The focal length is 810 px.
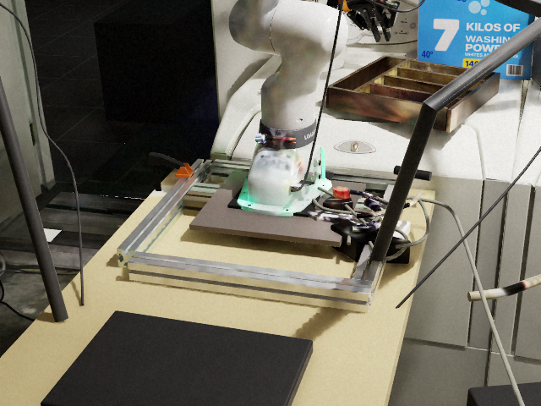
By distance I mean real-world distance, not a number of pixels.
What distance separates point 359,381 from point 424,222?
0.520m

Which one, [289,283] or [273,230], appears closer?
[289,283]

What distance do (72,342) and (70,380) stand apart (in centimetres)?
13.1

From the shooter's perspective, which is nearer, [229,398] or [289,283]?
[229,398]

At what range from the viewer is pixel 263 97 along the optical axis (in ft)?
5.319

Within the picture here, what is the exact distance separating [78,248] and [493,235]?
5.969 ft

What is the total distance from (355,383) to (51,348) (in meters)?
0.487

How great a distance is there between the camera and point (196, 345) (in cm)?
124.9

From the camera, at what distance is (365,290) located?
134.5cm

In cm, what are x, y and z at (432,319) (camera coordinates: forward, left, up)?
(190.9, -38.3, -27.5)

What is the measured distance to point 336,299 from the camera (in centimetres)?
137.2

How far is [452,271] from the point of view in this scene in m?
1.836

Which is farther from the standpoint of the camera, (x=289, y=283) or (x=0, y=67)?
(x=0, y=67)

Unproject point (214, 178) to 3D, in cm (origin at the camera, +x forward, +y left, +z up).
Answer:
(183.2, 12.8, 5.7)

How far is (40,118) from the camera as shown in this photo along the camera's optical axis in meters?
1.628

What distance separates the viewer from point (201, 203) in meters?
1.668

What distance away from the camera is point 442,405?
2.016 m

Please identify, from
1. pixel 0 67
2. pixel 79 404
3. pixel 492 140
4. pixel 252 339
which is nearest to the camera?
pixel 79 404

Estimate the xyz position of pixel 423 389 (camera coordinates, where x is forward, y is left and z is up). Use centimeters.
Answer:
(201.1, -38.2, -46.4)

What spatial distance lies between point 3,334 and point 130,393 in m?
1.733

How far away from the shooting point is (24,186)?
1328 mm

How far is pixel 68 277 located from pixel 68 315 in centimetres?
172.1

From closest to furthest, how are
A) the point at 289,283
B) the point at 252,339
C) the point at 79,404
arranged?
the point at 79,404, the point at 252,339, the point at 289,283
